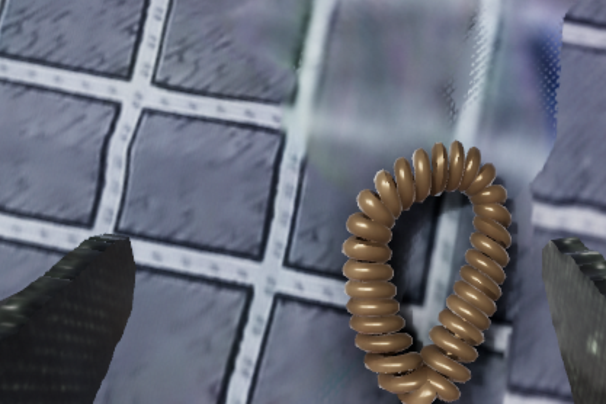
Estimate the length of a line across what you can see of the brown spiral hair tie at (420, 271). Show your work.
Real span: about 3.6 cm
Edge pixels: (343, 271), (503, 271)
Apparent span = 503 - 343 = 160 px
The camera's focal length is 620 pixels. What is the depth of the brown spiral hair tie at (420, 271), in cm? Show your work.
Distance from the camera = focal length * real span / apparent span = 620 * 3.6 / 160 = 13.9 cm
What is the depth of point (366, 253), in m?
0.14
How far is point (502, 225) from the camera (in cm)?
14.3
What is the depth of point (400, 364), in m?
0.14
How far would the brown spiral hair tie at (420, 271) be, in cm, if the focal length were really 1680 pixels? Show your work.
Distance from the camera = focal length * real span / apparent span = 1680 * 3.6 / 160 = 37.8 cm
